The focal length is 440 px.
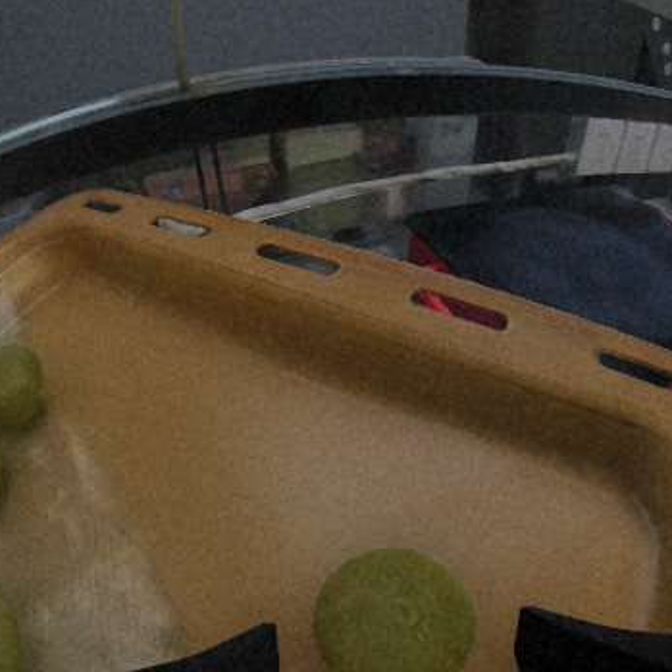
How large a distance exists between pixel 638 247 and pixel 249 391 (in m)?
0.422

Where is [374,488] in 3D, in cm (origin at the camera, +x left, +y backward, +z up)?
(-1.1, -12.6, -4.5)

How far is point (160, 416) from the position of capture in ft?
0.478

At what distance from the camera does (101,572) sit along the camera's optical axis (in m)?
0.104

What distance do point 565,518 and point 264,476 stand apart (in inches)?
3.63

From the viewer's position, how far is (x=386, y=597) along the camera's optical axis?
83 millimetres

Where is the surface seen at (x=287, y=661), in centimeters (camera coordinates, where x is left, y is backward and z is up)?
(1.4, -9.0, -8.1)

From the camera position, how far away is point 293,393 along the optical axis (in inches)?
6.00

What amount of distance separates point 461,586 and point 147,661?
0.084m

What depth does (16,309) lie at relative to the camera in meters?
0.186

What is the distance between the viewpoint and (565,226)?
0.401 m

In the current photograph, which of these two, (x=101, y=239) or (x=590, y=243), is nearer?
(x=101, y=239)

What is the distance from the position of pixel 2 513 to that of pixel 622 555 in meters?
0.201

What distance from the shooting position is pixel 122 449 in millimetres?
136

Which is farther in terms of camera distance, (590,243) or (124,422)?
(590,243)

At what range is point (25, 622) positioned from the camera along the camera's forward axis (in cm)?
8.9

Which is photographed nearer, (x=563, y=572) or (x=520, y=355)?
(x=563, y=572)
